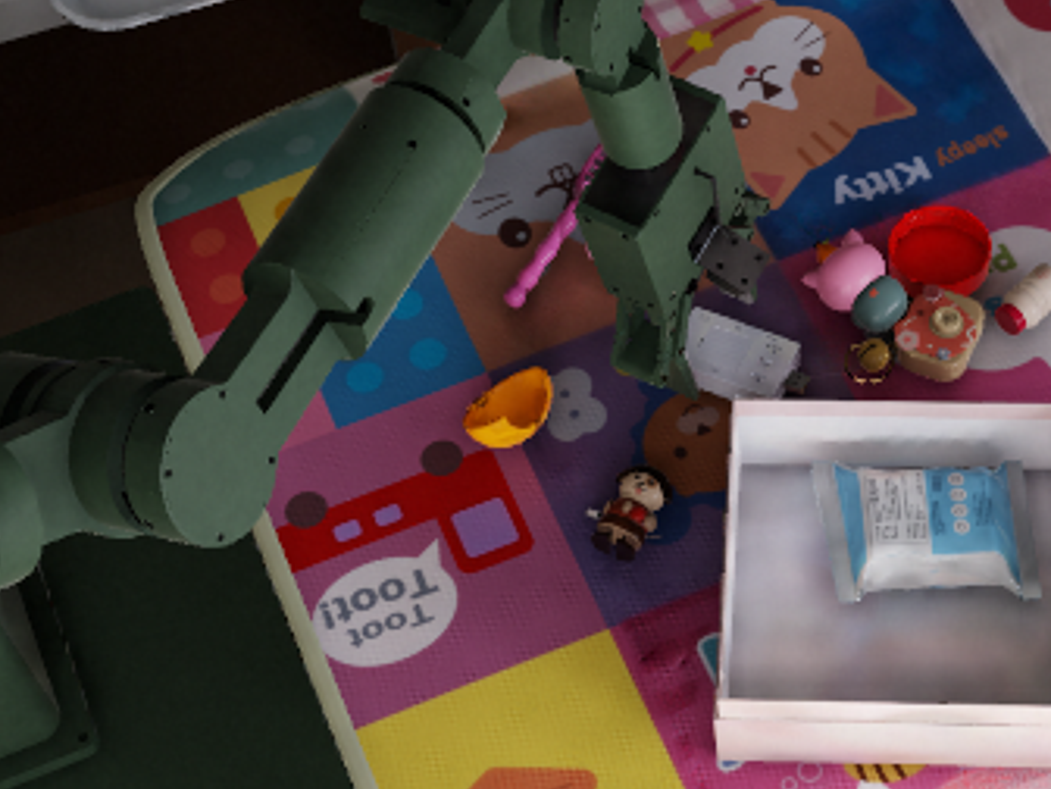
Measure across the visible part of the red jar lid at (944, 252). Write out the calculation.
Actual span ~ 6.4 cm
Opposite edges: (889, 252), (990, 252)
Span in the image = 990 - 889 = 101 px
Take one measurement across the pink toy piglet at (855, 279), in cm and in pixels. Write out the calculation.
Actual span ~ 7.2 cm
Opposite edges: (815, 244), (899, 318)
Span in the image = sqrt((899 - 815)**2 + (318 - 244)**2) = 112 px
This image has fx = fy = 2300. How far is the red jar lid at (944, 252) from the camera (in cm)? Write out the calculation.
Distance from the camera = focal length * actual span / span in the image = 2300 * 6.4 / 101 = 145.7 cm
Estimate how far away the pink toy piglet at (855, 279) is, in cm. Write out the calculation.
Distance from the camera = focal length * actual span / span in the image = 2300 * 7.2 / 112 = 147.9 cm
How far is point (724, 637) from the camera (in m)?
1.263
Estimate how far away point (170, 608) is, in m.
1.580
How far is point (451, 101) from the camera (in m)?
1.029
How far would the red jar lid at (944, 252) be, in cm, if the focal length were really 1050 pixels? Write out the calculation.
Distance from the camera = focal length * actual span / span in the image = 1050 * 6.4 / 101 = 66.5 cm
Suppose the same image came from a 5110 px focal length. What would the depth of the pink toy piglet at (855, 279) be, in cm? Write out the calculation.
Distance from the camera = focal length * actual span / span in the image = 5110 * 7.2 / 112 = 328.5 cm
